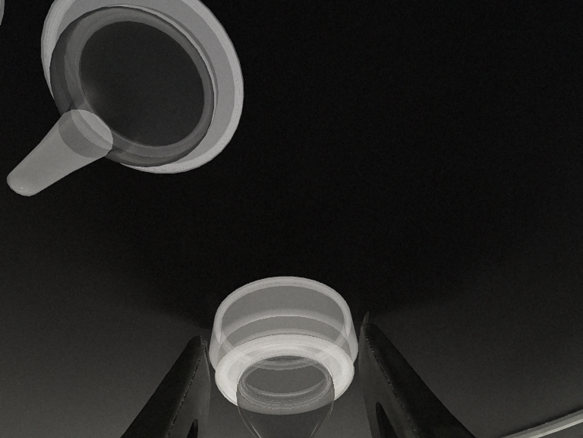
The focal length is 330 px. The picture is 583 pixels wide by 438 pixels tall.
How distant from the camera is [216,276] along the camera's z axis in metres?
0.09

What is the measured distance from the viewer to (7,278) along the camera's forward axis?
0.09 metres

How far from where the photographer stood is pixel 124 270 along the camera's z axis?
0.296ft

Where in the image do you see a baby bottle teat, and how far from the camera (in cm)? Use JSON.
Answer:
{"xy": [185, 65], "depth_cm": 5.2}

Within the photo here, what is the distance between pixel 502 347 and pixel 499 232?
5.6cm

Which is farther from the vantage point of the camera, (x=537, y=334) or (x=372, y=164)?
(x=537, y=334)

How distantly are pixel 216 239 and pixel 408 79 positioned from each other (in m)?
0.06

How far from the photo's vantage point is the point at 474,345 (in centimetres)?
11.9

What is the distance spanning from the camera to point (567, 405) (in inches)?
5.84

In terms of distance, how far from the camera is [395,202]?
82 millimetres

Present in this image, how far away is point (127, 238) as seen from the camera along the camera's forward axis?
84mm

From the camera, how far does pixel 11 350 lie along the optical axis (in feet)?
0.35

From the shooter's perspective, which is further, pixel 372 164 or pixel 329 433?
pixel 329 433

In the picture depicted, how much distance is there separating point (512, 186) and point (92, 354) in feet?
0.44

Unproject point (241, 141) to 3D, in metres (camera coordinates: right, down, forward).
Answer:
(-0.011, -0.017, 0.071)

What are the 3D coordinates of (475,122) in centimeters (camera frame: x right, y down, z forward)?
(4.0, -2.1, 7.2)

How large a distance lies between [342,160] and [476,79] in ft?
0.10

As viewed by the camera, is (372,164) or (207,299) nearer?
(372,164)
